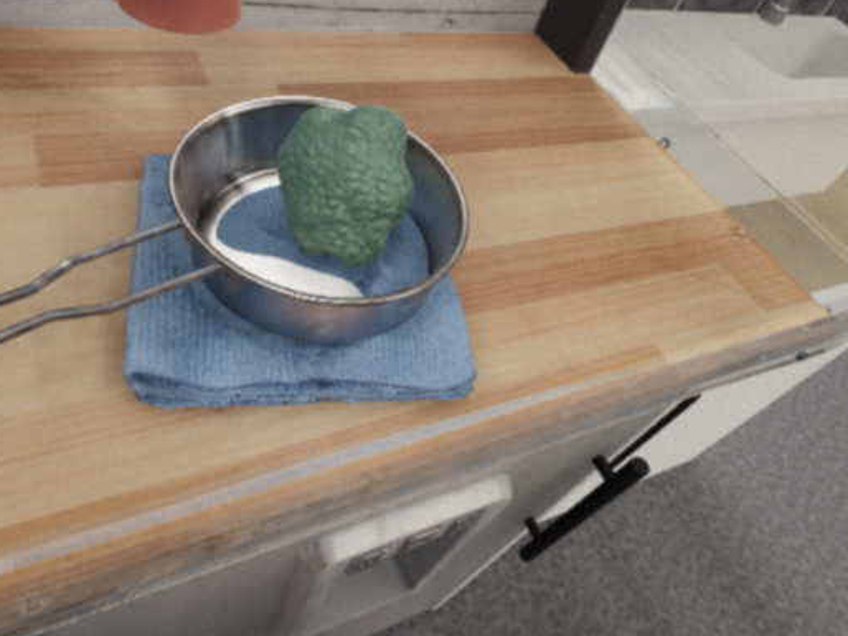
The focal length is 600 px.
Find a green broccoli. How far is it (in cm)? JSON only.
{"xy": [340, 204], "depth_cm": 18.0}
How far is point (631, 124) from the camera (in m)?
0.343
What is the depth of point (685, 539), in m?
0.874
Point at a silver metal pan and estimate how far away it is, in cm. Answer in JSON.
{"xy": [235, 278], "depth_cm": 16.8}
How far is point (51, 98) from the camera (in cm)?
24.4
